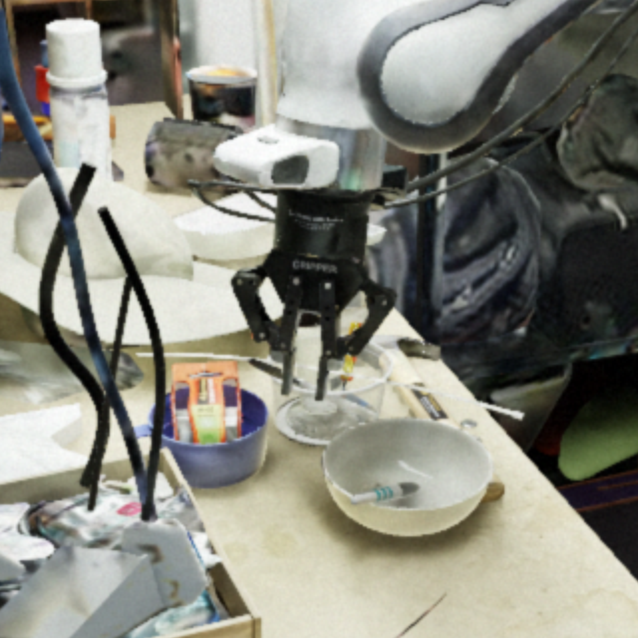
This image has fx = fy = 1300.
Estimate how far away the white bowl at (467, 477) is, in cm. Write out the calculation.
True size ≈ 13.7 cm
Edge pixels: (324, 476), (491, 476)
Size in pixels = 491 - 324 = 167 px
Depth = focal length * true size / size in pixels = 1300 * 13.7 / 167 = 106.6 cm
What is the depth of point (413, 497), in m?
1.105
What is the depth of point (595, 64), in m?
2.503
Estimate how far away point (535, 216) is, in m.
2.027
